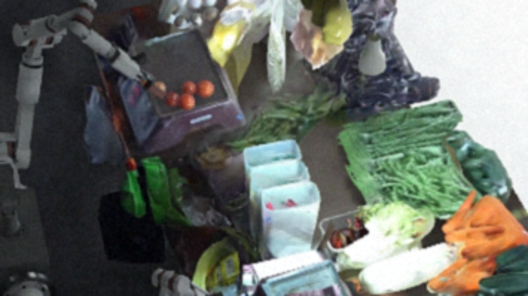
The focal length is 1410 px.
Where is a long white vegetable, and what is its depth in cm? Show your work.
Pixel: (421, 269)
Edges: (358, 284), (457, 256)
Size in the image = √((457 - 358)² + (284 - 256)²) = 103 px
Physical size ≈ 29.9 cm
Distance = focal length × physical size / size in the image = 1410 × 29.9 / 103 = 409.3 cm
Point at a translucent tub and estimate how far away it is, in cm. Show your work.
Pixel: (287, 223)
Edges: (260, 221), (316, 221)
Size in the image = 316 - 260 = 56 px
Physical size ≈ 15.6 cm
Distance = focal length × physical size / size in the image = 1410 × 15.6 / 56 = 392.8 cm
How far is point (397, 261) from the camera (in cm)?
387.8
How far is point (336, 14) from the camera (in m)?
3.654
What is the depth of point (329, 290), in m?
3.632
